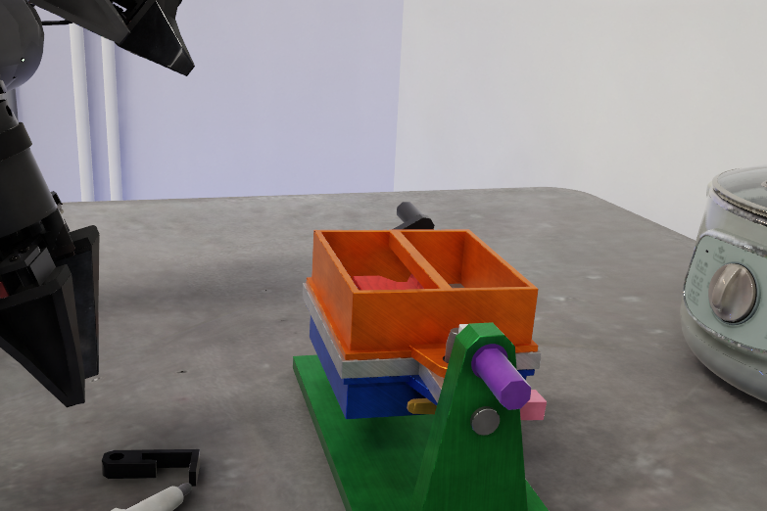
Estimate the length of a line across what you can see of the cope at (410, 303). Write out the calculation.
Actual size ≈ 13.0 cm
Endpoints: (316, 304), (536, 302)
Apparent size = √((536 - 316)² + (304 - 302)²) = 220 px
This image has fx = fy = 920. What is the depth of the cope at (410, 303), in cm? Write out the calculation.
Distance = focal length × actual size / apparent size = 920 × 13.0 / 220 = 54.4 cm
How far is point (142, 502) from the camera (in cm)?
46.7
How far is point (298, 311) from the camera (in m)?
0.773
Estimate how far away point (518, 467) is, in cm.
45.0
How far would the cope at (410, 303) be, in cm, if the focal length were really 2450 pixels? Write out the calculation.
Distance = focal length × actual size / apparent size = 2450 × 13.0 / 220 = 144.8 cm
